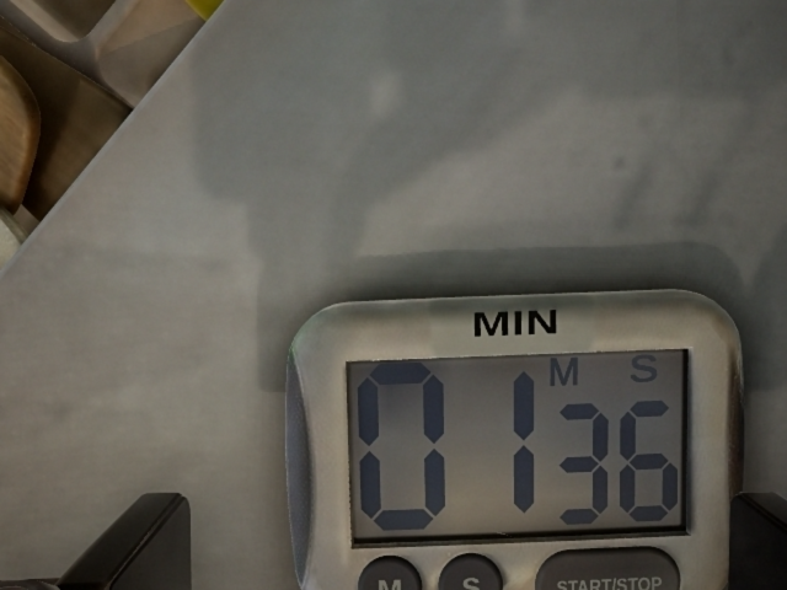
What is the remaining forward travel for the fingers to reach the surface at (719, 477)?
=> about 0.3 in
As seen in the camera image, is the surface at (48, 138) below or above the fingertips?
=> above
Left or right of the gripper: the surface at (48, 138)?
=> left
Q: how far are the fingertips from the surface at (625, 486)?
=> about 1.4 in
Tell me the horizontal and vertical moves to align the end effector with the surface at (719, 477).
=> 2.0 in right, 0.3 in up
